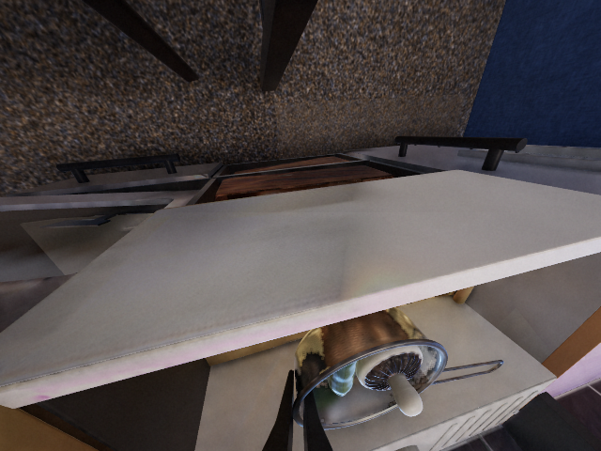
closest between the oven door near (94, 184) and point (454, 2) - the oven door near (94, 184)
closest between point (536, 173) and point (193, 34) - point (536, 173)
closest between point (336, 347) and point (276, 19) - point (336, 347)
